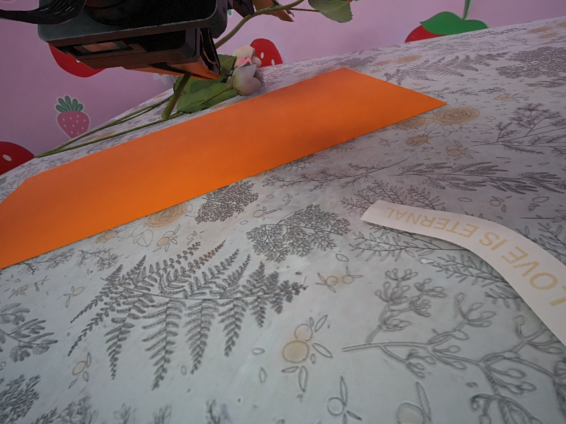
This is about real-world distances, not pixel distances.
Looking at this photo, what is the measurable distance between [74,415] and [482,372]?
18.7 cm

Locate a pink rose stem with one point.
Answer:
[334, 7]

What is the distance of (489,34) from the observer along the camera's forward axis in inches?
17.48

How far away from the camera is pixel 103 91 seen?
2.521 ft

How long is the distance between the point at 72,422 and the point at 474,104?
1.248ft

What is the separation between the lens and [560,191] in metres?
0.17

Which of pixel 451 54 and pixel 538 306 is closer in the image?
pixel 538 306

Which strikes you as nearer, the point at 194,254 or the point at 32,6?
the point at 194,254

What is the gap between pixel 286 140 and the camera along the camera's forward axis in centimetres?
33.7

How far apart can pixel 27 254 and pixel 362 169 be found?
32.1cm

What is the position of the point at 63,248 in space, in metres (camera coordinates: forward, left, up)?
(0.292, 0.203, -0.034)

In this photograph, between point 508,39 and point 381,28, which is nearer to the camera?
point 508,39

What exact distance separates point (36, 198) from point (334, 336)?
17.80 inches

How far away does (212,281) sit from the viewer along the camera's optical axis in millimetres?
198

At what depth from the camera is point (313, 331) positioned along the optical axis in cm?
14.8

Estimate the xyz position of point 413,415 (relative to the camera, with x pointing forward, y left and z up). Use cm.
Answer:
(10.8, -4.9, -7.6)

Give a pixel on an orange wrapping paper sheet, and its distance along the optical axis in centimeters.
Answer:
(131, 183), 36.5 centimeters

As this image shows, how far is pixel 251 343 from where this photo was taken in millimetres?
153

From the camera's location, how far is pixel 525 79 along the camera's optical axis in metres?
0.29
